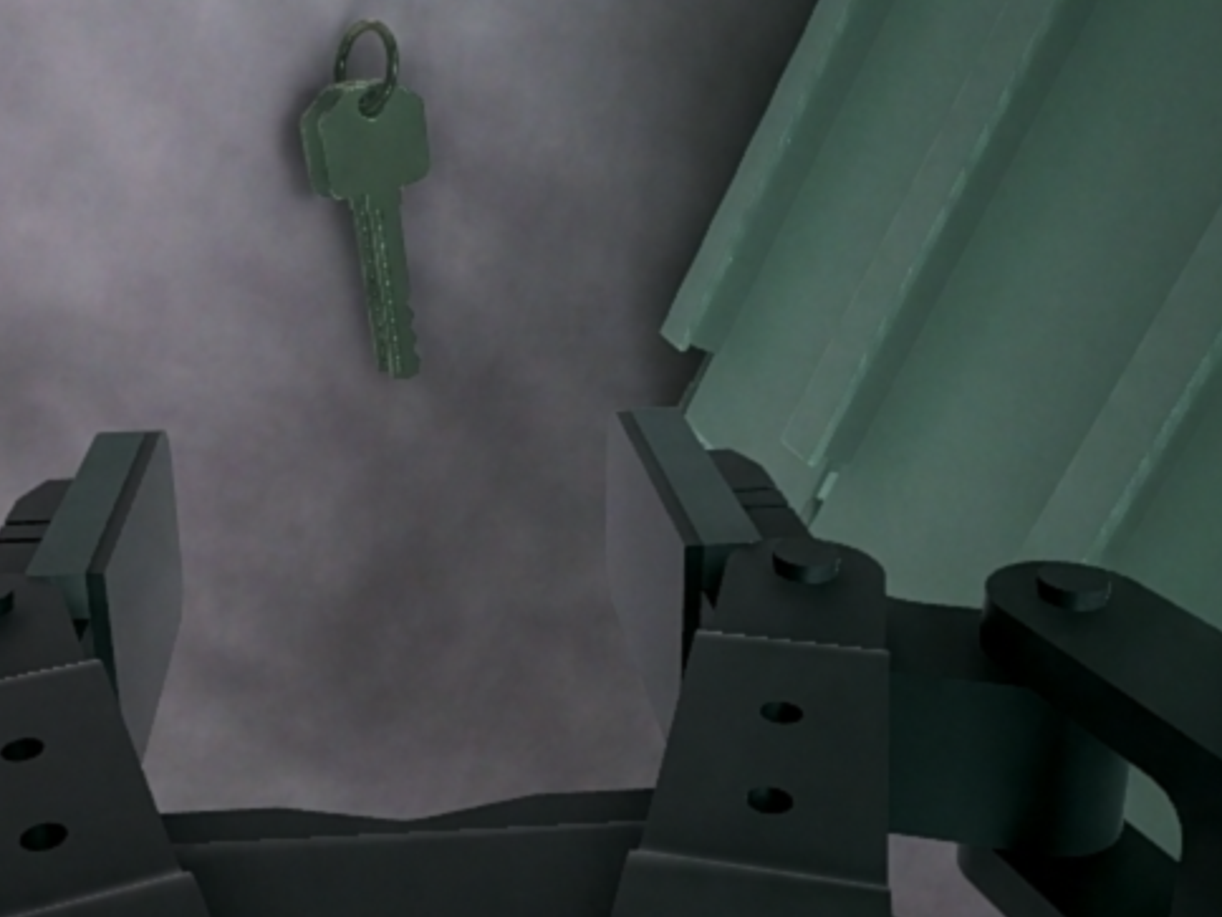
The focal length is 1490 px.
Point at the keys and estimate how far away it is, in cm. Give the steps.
Location: (359, 135)
Endpoints: (351, 28), (394, 378)
Span in the image = sqrt((394 - 351)^2 + (378 - 28)^2) = 353 px
Physical span ≈ 6.7 cm
Depth = focal length * physical span / span in the image = 1490 * 6.7 / 353 = 28.3 cm
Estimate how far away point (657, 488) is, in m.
0.134
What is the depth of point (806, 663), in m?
0.092
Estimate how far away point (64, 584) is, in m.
0.121
